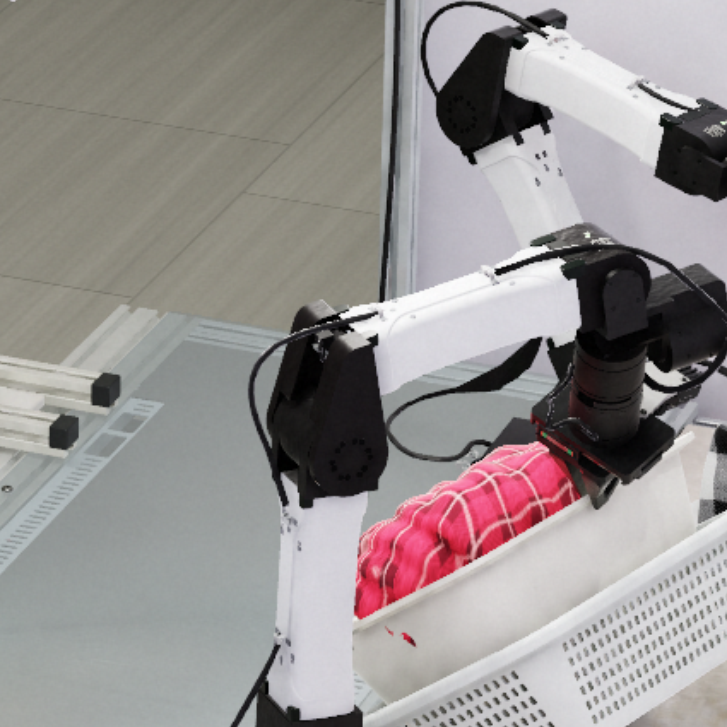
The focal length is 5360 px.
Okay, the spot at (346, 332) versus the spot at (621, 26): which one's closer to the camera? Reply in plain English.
In the comparison between the spot at (346, 332) and the spot at (621, 26), the closer to the camera is the spot at (346, 332).
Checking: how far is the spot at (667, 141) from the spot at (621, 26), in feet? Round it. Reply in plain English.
Measured point to point, the spot at (667, 141) and the spot at (621, 26) are 1 ft apart.
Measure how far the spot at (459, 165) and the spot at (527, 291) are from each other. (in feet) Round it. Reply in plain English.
distance from the spot at (459, 165) to the spot at (527, 291) is roughly 3 ft
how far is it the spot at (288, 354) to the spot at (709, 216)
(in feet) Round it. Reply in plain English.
The actual distance between the spot at (288, 354) and the spot at (709, 216) is close to 3 ft.
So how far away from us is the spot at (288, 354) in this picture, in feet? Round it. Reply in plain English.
The distance from the camera to the spot at (288, 354) comes out to 14 ft.
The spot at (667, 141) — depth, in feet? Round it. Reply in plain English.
The estimated depth of the spot at (667, 141) from the camera is 16 ft.
